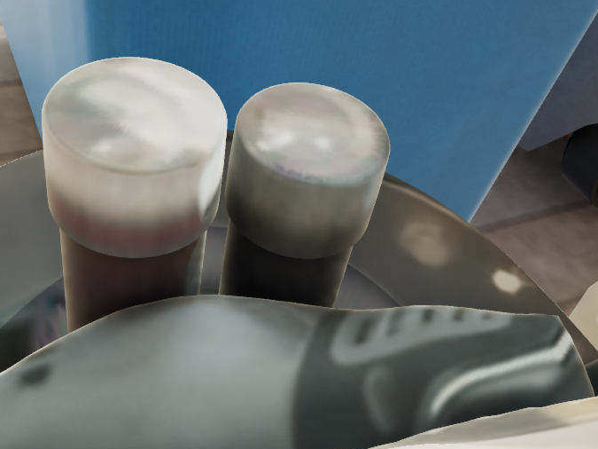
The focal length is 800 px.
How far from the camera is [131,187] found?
15.5 centimetres

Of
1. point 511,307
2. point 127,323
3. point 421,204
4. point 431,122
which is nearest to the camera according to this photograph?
point 127,323

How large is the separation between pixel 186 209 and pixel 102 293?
1.32 inches

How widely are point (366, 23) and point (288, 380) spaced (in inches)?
11.92

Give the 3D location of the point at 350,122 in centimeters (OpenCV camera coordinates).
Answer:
(1.2, -2.5, 19.2)

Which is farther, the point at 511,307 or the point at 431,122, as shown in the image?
the point at 431,122

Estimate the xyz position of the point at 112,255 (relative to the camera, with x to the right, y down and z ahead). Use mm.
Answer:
(-40, 6, 170)

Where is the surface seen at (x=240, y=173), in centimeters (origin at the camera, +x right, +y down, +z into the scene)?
(-1.4, -1.2, 18.6)

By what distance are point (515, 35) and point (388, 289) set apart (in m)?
0.308

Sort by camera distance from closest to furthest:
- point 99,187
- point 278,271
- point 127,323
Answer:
point 99,187 → point 127,323 → point 278,271

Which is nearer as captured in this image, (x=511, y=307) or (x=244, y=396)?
(x=244, y=396)

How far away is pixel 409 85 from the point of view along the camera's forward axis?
0.494 m

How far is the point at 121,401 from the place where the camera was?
16.3 centimetres

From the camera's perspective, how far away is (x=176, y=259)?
180 mm

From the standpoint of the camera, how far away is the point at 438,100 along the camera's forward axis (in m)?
0.517

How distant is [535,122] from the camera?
0.796 m

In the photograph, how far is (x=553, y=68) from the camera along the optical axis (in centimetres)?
54.2

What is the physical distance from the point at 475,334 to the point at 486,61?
0.347 meters

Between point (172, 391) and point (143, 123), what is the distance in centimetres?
5.5

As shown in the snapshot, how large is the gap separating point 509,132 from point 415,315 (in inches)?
16.65

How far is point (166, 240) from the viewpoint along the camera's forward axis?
169mm

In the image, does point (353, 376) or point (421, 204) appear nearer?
point (353, 376)

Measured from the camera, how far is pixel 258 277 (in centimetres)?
20.5
